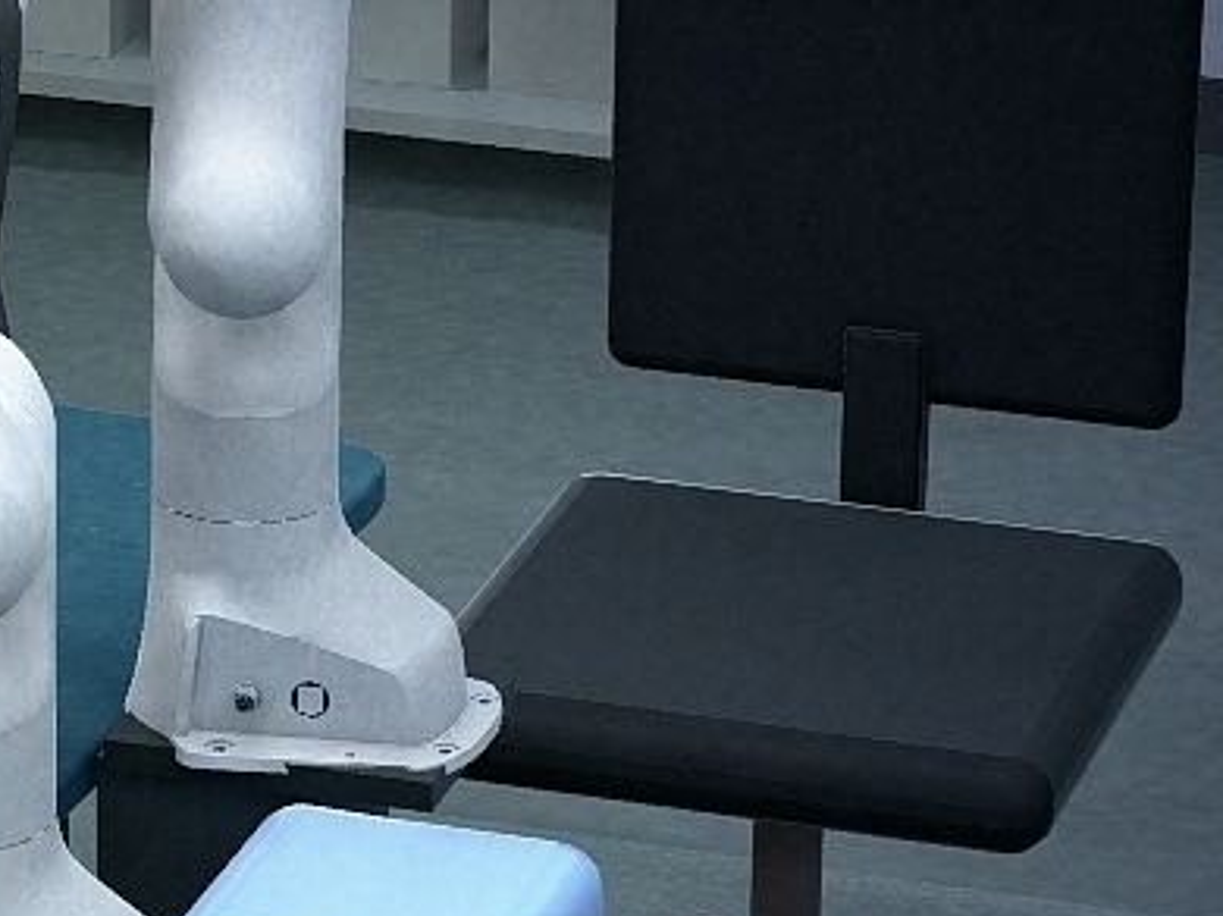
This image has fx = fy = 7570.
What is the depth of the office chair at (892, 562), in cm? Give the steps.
Actual size ≈ 48.8 cm
Opposite edges: (514, 548), (1182, 573)
Size in pixels = √((1182 - 514)² + (573 - 548)²) = 668 px
Distance from the camera = focal length · actual size / size in pixels = 7570 · 48.8 / 668 = 553.0 cm
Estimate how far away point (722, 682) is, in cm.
532.5
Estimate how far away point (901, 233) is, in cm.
558.7
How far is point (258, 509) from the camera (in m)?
4.425
